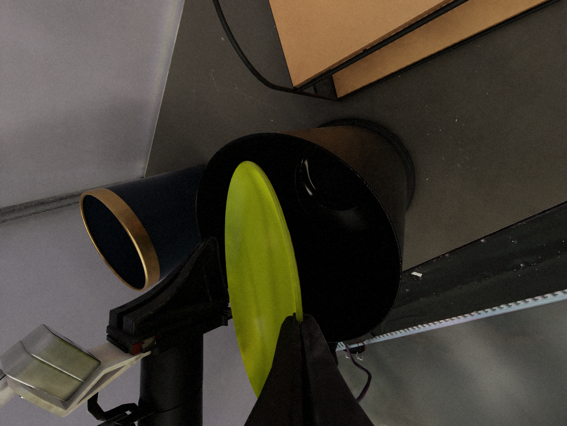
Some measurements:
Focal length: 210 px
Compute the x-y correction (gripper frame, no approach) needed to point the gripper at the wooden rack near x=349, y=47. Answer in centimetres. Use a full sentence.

The alignment correction needed for the wooden rack near x=349, y=47 in the tool frame is 5.1 centimetres right and 18.2 centimetres up.

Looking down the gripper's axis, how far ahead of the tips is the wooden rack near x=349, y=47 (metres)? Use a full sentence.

Projected onto the approach axis, the distance from the fingertips to the wooden rack near x=349, y=47 comes to 0.123 metres.

